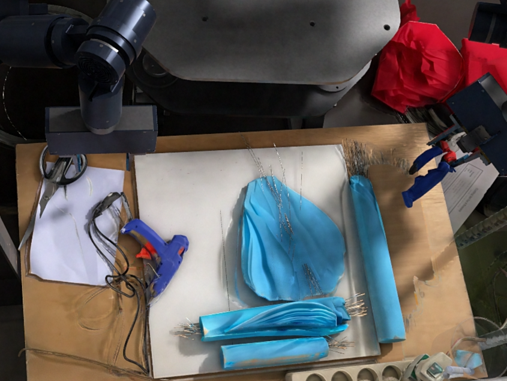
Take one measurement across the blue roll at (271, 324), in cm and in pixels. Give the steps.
Real size ≈ 5.1 cm
Opposite edges: (269, 305), (273, 335)
Size in the image = √((273 - 269)² + (335 - 305)²) = 30 px
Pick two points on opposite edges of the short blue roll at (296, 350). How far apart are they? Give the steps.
Real size ≈ 23.2 cm
Opposite edges: (220, 359), (352, 344)
Size in the image = √((352 - 220)² + (359 - 344)²) = 133 px
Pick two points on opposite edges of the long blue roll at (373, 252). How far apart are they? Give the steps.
Real size ≈ 4.6 cm
Opposite edges: (362, 255), (388, 250)
Size in the image = √((388 - 362)² + (255 - 250)²) = 26 px
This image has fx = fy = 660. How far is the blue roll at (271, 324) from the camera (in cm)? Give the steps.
Depth = focal length · real size / size in the image = 660 · 5.1 / 30 = 112.2 cm
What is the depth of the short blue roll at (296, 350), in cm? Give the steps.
Depth = focal length · real size / size in the image = 660 · 23.2 / 133 = 115.1 cm
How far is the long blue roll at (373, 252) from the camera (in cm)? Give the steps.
Depth = focal length · real size / size in the image = 660 · 4.6 / 26 = 116.8 cm
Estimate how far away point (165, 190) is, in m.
1.198
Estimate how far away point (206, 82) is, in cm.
127.9
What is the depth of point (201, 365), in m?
1.098
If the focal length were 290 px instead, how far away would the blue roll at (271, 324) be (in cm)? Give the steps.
Depth = focal length · real size / size in the image = 290 · 5.1 / 30 = 49.3 cm
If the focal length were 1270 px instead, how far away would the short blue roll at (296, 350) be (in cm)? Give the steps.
Depth = focal length · real size / size in the image = 1270 · 23.2 / 133 = 221.5 cm
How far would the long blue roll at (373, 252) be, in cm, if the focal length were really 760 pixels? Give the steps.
Depth = focal length · real size / size in the image = 760 · 4.6 / 26 = 134.5 cm
